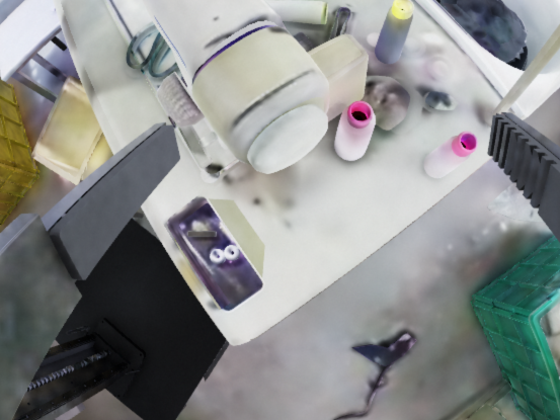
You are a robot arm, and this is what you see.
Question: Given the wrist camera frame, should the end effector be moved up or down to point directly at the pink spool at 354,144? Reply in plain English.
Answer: Down, in its own frame.

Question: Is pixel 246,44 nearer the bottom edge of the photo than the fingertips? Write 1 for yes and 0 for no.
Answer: 0.

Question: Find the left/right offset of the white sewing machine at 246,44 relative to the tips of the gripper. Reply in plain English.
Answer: Approximately 6.7 centimetres left.

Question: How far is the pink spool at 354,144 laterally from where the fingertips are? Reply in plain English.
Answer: 2.3 centimetres right, approximately.

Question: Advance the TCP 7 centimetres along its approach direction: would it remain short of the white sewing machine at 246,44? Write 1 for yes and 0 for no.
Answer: 1

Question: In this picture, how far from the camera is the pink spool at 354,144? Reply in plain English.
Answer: Roughly 37.7 centimetres.

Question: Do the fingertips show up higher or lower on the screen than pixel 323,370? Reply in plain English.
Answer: In the camera image, the fingertips appear higher than pixel 323,370.

